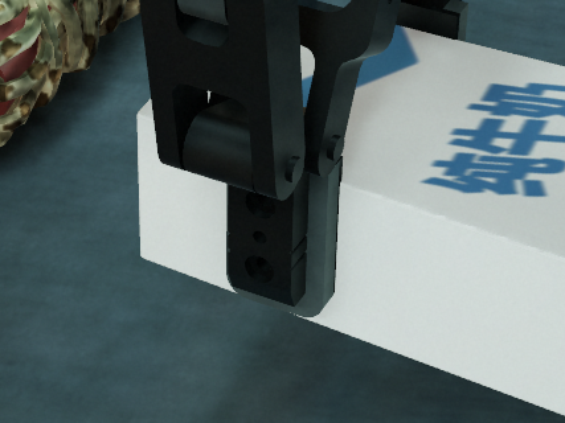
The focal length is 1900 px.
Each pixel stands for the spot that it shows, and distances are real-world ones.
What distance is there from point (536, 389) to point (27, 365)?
0.135m

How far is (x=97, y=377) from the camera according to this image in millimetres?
450

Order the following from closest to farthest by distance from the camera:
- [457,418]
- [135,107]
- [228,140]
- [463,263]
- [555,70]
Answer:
[228,140] → [463,263] → [555,70] → [457,418] → [135,107]

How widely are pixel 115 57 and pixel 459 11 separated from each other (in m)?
0.173

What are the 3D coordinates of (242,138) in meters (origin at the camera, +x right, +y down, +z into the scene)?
(-0.007, -0.013, 0.340)

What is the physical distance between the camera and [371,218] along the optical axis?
0.373 meters

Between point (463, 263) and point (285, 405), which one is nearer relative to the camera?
point (463, 263)

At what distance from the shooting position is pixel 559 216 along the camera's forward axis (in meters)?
0.365

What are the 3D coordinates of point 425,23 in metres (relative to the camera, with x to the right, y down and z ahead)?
(0.031, -0.041, 0.416)

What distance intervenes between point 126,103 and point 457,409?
151 mm

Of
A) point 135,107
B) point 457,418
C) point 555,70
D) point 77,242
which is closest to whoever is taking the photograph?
point 555,70

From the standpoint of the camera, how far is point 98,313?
1.536 ft

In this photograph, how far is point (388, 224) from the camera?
371mm

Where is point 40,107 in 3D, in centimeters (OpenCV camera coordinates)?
(-6.9, -2.9, 54.0)

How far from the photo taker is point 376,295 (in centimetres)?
38.3

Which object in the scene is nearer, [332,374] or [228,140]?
[228,140]

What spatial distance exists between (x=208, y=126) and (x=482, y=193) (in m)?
0.060

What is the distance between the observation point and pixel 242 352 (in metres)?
0.458

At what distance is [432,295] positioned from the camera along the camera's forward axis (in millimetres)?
376

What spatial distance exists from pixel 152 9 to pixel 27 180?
19.8cm

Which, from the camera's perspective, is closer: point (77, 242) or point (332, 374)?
point (332, 374)

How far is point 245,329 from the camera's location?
0.465 m

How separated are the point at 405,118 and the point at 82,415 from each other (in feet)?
0.357
